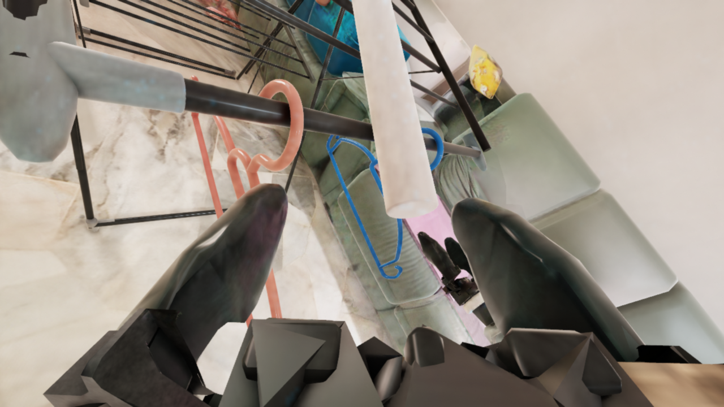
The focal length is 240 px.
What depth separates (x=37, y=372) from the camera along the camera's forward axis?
519 millimetres

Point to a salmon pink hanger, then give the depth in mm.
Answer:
(281,160), 157 mm

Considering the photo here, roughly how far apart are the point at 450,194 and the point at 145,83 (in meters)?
1.240

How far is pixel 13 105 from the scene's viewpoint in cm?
7.4

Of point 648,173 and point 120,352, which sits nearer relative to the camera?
point 120,352

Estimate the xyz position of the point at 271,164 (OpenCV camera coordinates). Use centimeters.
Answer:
(-6.4, -2.7, 16.6)

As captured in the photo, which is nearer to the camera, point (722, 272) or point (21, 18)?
point (21, 18)

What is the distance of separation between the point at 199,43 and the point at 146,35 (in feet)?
0.794

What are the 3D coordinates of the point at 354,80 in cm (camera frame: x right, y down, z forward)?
(-3.1, -50.6, 96.9)

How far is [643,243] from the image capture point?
1017 millimetres

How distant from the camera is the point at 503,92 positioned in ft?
4.400

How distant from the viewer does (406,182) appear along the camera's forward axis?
0.536ft

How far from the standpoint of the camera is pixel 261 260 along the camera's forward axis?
0.250 ft

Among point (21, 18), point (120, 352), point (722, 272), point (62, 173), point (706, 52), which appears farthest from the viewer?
point (722, 272)

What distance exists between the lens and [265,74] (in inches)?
53.42

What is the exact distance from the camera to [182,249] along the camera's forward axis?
2.608 ft

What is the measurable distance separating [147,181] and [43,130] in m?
0.994

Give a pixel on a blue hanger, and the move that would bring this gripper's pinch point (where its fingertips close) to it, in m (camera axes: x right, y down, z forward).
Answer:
(375,176), offset (0.017, -0.045, 0.267)

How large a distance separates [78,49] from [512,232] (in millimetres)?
167
